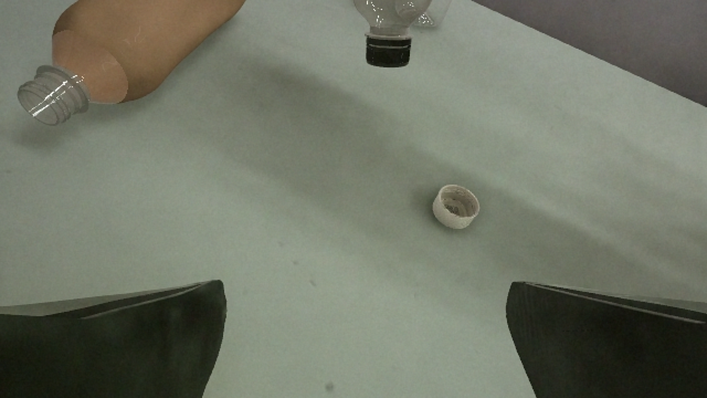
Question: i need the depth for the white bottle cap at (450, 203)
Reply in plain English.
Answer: It's about 30.7 cm away.

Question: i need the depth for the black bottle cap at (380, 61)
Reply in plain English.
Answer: It's about 27.7 cm away.

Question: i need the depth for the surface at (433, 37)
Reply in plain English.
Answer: It's about 47.1 cm away.

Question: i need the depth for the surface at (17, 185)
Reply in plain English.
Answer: It's about 23.9 cm away.

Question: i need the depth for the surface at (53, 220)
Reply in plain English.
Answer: It's about 23.1 cm away.

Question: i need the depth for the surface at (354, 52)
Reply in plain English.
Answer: It's about 41.2 cm away.

